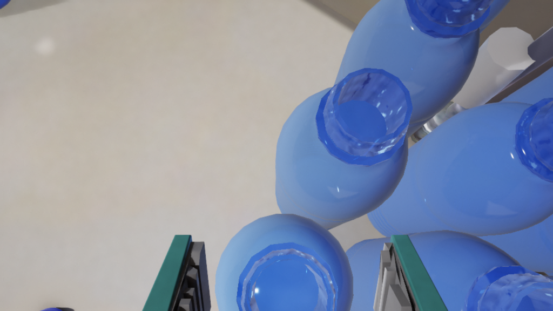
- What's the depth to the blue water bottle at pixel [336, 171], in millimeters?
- 147 millimetres.
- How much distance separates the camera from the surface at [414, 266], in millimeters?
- 89 millimetres.
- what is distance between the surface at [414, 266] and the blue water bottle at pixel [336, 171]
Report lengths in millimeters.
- 62 millimetres.
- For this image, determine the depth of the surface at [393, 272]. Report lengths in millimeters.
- 88 millimetres.
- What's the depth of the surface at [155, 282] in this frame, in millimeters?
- 85 millimetres.
